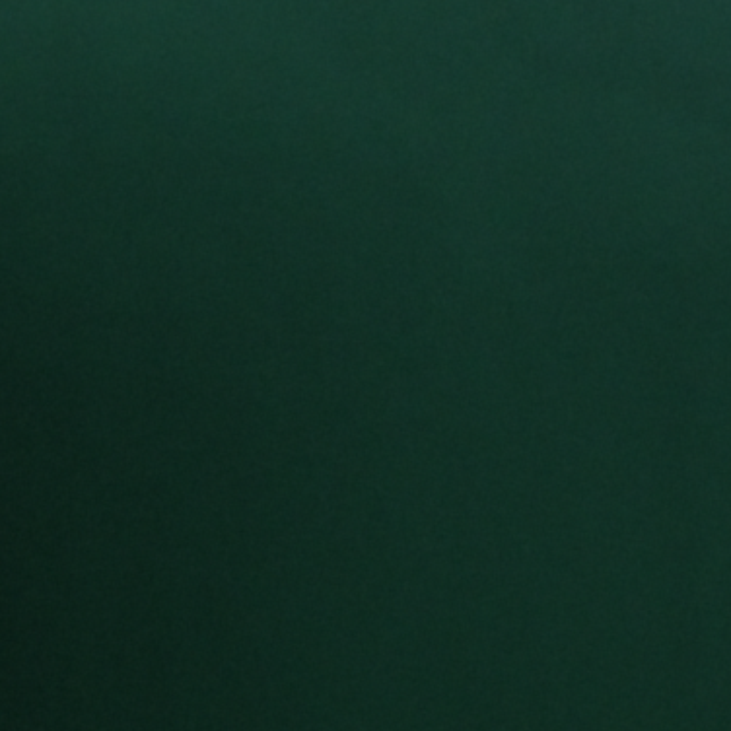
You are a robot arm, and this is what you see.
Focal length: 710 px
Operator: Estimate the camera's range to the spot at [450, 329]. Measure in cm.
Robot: 2.2 centimeters
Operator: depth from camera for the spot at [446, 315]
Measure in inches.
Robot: 0.9 inches
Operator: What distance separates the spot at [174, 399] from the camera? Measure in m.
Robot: 0.020 meters
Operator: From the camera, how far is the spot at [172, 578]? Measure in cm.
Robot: 1.9 centimeters
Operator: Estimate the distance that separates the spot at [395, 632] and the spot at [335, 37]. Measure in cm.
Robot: 2.0 centimeters
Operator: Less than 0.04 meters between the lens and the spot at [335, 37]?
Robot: yep
